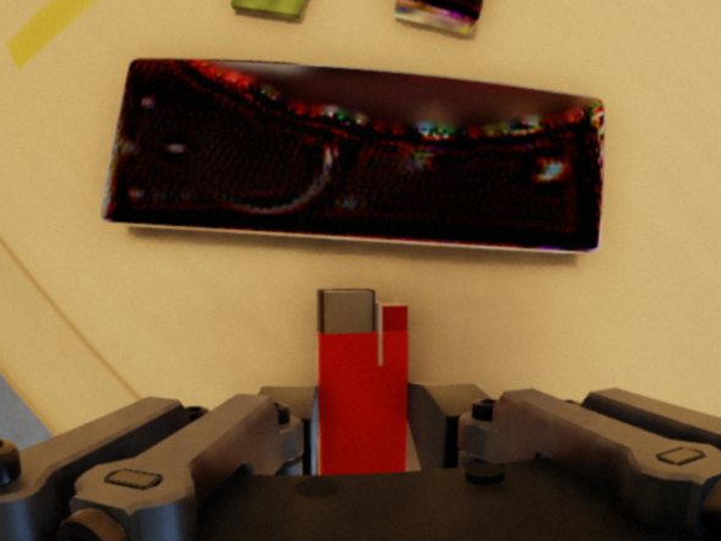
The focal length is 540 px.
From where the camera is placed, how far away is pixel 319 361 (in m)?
0.145

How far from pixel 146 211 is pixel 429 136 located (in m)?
0.085

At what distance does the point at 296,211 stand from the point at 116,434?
102mm

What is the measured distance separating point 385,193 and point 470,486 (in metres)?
0.104

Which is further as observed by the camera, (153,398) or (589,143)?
(589,143)

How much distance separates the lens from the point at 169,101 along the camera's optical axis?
0.149 meters

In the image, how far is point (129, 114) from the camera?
0.148m

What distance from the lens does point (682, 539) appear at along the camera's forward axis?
40mm

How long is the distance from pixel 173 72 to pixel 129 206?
0.043m

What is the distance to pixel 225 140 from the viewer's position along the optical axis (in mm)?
150

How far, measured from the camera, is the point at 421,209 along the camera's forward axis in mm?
152

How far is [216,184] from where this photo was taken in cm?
15.0

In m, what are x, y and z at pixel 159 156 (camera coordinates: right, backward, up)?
(-0.059, -0.149, 0.033)

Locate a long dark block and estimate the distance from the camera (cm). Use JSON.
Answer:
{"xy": [211, 148], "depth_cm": 15.0}

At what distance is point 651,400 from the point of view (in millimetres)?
67

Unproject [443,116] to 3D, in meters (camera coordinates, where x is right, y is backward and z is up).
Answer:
(0.024, -0.152, 0.044)

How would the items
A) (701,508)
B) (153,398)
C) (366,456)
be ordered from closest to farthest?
(701,508) → (153,398) → (366,456)

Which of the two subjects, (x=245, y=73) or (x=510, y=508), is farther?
(x=245, y=73)
